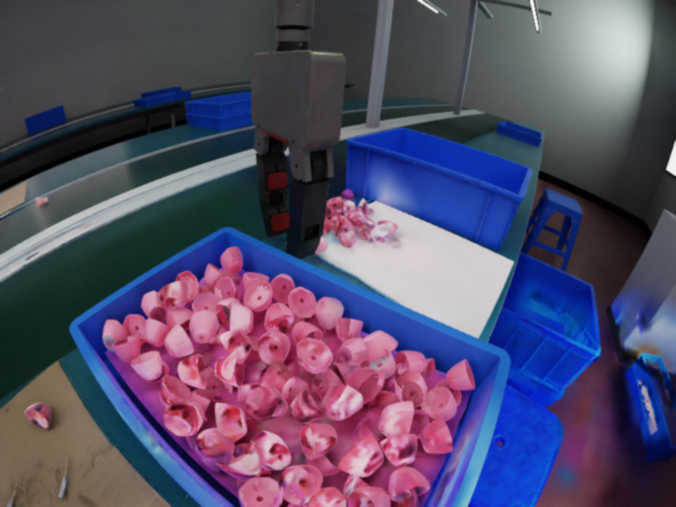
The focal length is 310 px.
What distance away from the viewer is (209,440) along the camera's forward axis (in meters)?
0.188

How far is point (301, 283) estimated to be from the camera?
37.1 cm

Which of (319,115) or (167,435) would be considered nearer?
(167,435)

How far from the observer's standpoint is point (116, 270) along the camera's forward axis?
0.470 m

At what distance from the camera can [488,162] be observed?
74.5 centimetres

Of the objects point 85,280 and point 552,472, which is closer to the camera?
point 85,280

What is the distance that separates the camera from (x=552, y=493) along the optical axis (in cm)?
66.1

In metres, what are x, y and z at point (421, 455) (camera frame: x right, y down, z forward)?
(0.072, 0.175, 0.220)

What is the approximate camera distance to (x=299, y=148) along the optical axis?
345 mm

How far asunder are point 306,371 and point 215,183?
0.685 meters

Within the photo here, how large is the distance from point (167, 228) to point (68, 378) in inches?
15.85

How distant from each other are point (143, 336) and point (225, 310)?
10.3cm

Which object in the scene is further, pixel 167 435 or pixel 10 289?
pixel 10 289

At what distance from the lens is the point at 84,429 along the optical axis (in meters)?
0.213

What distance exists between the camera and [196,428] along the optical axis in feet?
0.657

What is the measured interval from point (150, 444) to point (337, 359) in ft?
0.623

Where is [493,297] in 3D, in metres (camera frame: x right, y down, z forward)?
(0.248, 0.071, 0.445)
